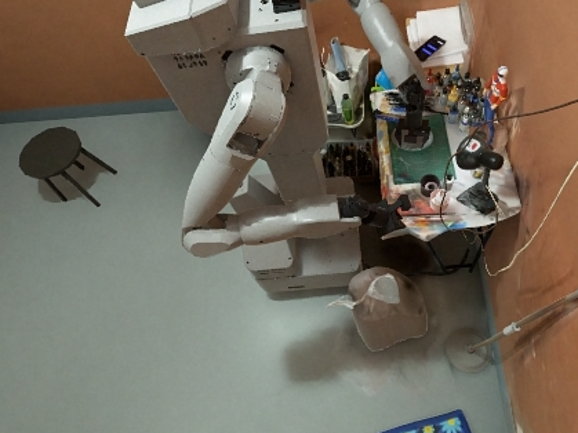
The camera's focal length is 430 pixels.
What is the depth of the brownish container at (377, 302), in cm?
197.3
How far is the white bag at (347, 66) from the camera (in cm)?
231.1
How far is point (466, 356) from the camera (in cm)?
187.2
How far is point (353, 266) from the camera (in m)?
1.893
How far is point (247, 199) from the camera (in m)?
1.681
